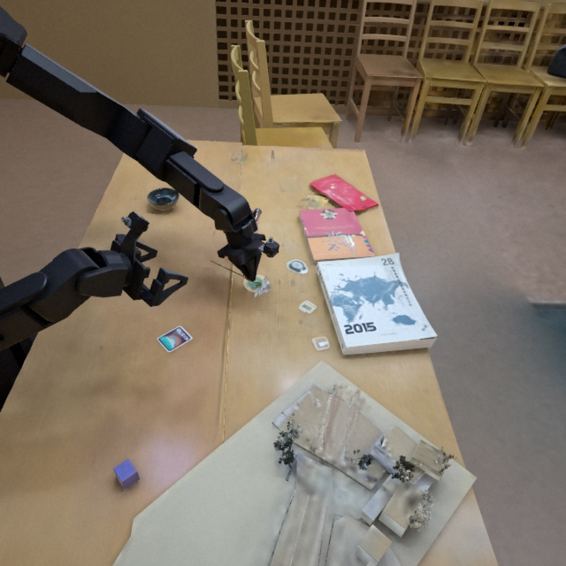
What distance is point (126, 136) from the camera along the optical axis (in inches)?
42.40

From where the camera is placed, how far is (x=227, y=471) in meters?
0.783

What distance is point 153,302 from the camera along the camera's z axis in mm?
789

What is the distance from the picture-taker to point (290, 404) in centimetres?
88.7

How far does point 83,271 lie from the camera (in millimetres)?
708

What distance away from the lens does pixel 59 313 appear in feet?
2.356

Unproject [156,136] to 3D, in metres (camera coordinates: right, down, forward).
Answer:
(-0.287, -0.331, 1.050)

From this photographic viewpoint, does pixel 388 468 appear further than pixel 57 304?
Yes

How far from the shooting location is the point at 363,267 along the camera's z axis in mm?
1158

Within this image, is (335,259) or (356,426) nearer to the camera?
(356,426)

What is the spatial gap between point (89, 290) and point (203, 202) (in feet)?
1.205

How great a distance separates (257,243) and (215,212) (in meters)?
0.114

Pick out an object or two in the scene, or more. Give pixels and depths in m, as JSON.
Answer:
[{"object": "dark glossy bowl", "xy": [158, 202], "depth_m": 1.358}, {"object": "white book", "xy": [380, 301], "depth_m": 1.074}, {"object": "red pouch", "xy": [340, 188], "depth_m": 1.480}]

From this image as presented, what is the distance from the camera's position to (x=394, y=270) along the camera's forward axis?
3.785 feet

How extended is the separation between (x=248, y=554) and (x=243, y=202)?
0.657 m

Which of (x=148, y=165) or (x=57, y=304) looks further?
(x=148, y=165)

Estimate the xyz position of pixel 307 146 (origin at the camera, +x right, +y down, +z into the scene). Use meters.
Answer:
(0.121, -0.678, 2.304)

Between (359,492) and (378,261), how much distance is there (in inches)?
22.88
